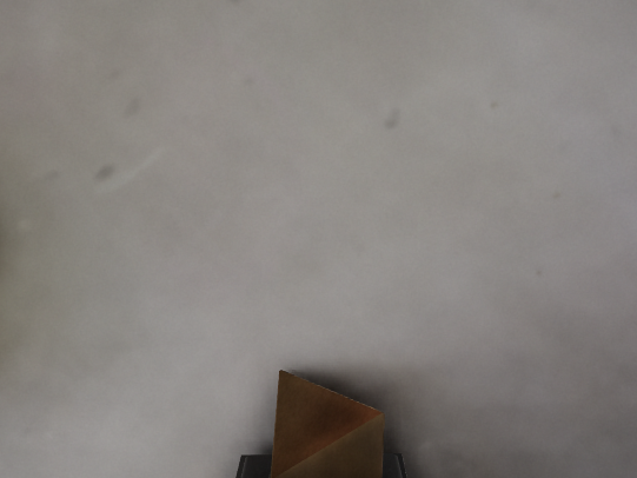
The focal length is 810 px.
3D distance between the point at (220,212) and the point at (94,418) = 52 mm
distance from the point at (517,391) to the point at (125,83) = 103 mm
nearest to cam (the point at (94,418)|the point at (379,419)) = the point at (379,419)
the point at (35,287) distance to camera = 169 mm
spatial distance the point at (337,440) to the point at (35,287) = 71 mm
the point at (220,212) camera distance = 165 mm
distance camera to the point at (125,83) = 162 mm
